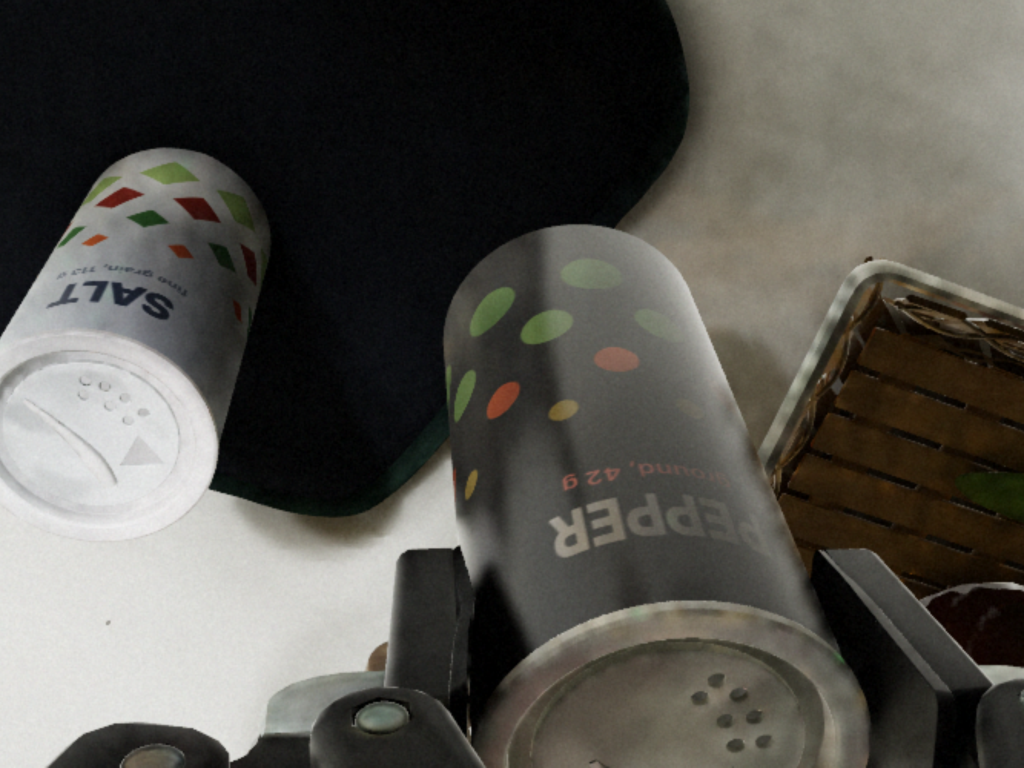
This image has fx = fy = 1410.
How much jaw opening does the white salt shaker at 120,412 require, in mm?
41 mm
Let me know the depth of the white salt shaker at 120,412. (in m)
0.232 m or so.
